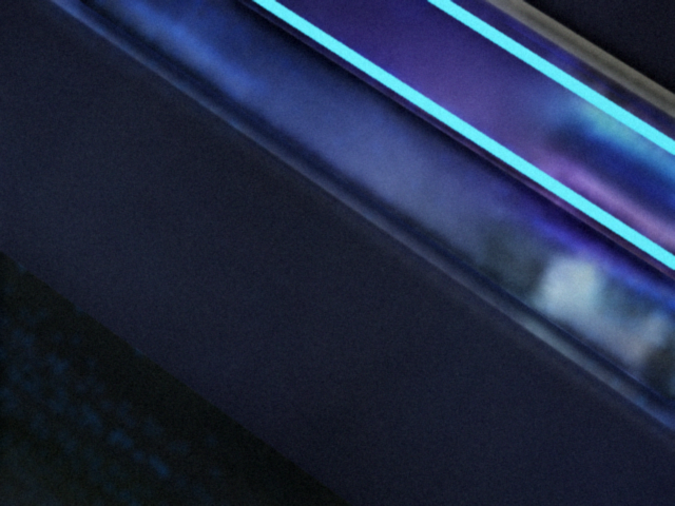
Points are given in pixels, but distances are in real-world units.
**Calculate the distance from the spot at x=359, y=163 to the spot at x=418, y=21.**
37 mm

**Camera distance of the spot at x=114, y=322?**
558 mm

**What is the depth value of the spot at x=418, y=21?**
542 mm

